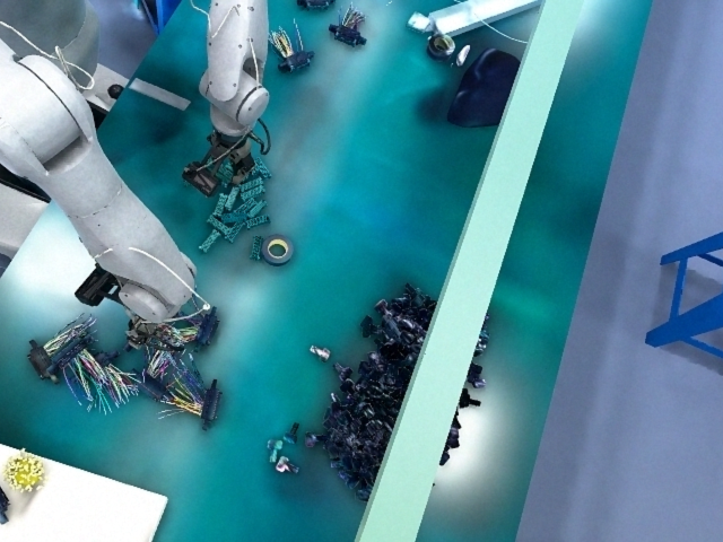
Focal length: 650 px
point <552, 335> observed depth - 1.38 m
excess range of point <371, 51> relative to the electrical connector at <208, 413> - 0.37 m
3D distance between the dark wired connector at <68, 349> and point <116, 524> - 0.31 m
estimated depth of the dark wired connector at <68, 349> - 1.15 m
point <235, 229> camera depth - 1.31 m
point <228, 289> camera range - 1.28 m
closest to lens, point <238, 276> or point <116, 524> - point <116, 524>
